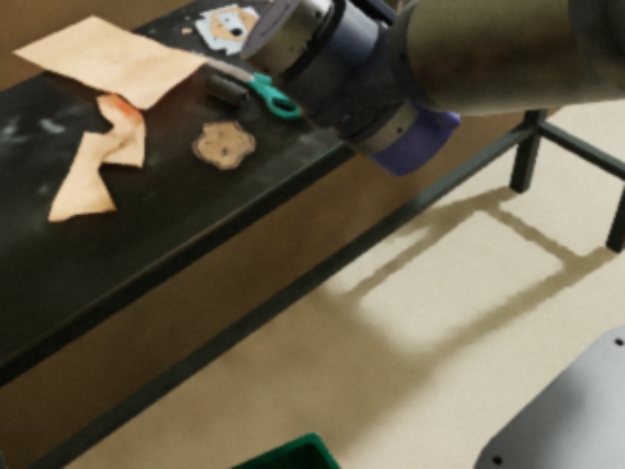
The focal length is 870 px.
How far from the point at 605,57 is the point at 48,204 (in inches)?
23.43

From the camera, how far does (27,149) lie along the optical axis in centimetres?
88.4

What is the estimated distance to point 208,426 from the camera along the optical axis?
1.688 m

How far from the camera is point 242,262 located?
1.681 meters

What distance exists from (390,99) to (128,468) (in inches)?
49.56

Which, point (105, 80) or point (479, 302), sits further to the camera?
point (479, 302)

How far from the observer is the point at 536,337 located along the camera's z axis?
1.860 metres

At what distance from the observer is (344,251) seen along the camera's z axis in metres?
1.714

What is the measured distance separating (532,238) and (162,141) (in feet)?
4.330

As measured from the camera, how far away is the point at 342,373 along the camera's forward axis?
1782mm

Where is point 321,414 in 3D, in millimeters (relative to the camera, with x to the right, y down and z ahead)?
(12, 334, 1716)

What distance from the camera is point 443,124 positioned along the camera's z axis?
1.937 ft

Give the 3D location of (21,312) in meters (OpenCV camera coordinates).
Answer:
(-0.250, 0.067, 0.739)

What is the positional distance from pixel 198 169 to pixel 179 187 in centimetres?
3.0

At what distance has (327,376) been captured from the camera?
1.774m

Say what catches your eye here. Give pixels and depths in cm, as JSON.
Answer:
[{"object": "large tan sheet", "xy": [118, 69], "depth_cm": 96.7}, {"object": "large tan offcut", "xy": [88, 192], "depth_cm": 83.5}]
